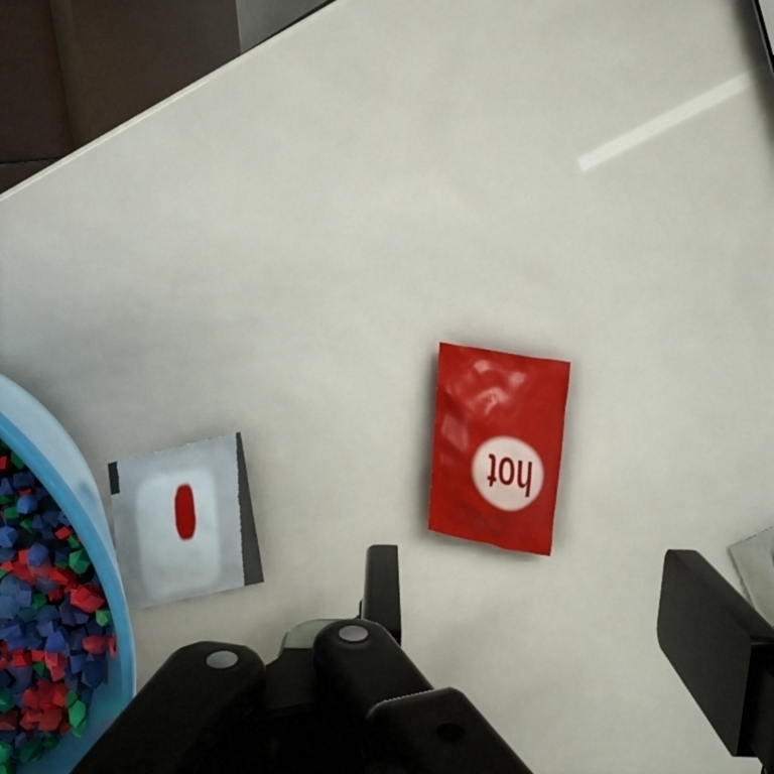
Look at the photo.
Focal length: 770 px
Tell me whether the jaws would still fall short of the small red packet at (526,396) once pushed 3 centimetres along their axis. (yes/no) Yes.
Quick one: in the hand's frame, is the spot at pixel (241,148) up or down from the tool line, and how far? 9.4 centimetres up.
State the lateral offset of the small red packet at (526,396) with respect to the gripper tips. 1.1 centimetres right.
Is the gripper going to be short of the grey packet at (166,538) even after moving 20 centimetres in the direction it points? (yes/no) No.
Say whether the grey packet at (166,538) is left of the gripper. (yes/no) Yes.
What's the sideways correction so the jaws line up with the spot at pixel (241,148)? 6.8 centimetres left.
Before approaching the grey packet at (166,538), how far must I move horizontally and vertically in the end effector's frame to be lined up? 9.7 centimetres left / 2.1 centimetres down.
